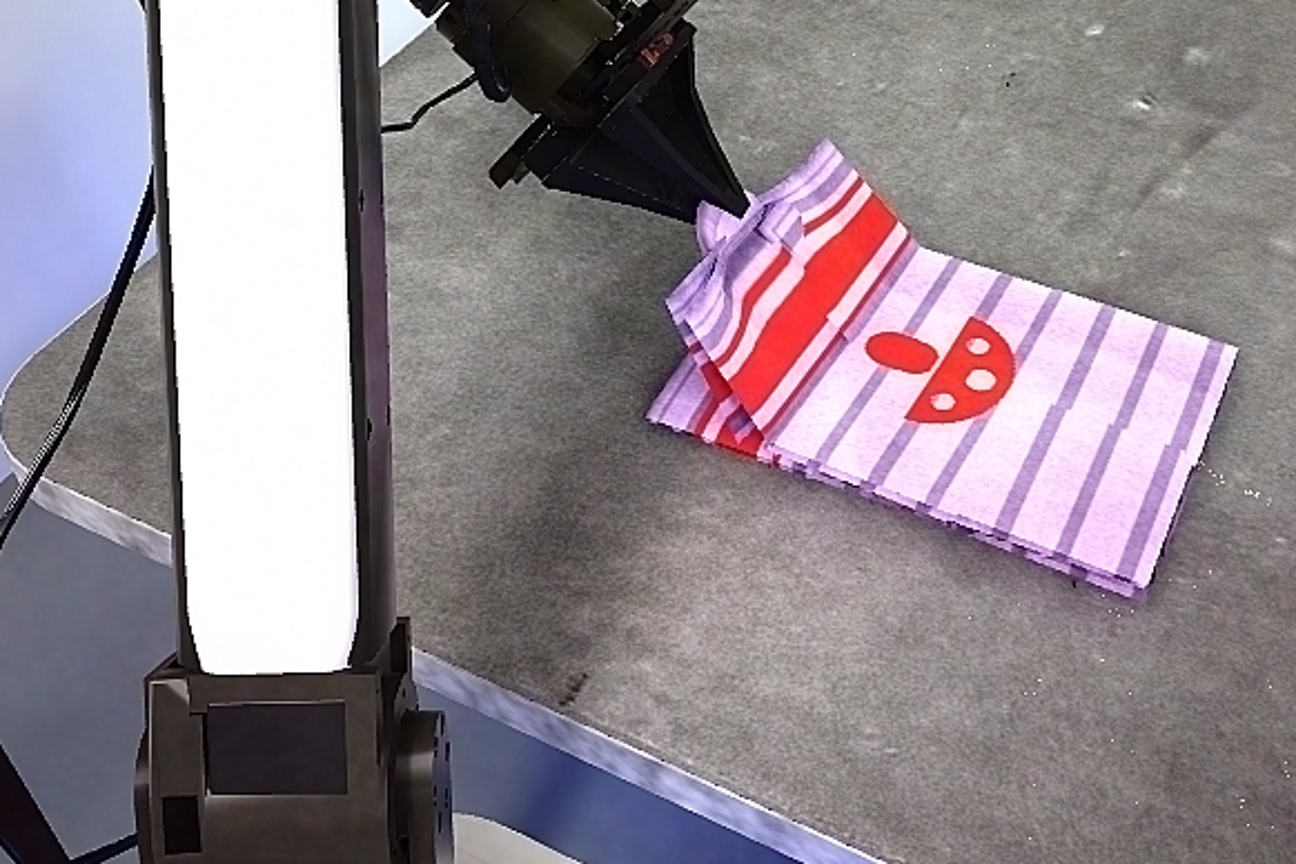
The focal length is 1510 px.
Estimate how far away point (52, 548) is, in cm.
159.2
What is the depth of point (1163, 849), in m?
0.543
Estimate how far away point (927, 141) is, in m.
0.846
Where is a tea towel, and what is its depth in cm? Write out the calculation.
Position in the image: (898, 395)
Endpoints: (697, 265), (1204, 451)
Span in pixels = sqrt((1204 - 697)^2 + (451 - 265)^2) = 540 px
Real span ≈ 23.6 cm
Depth = focal length * real span / span in pixels = 1510 * 23.6 / 540 = 66.0 cm
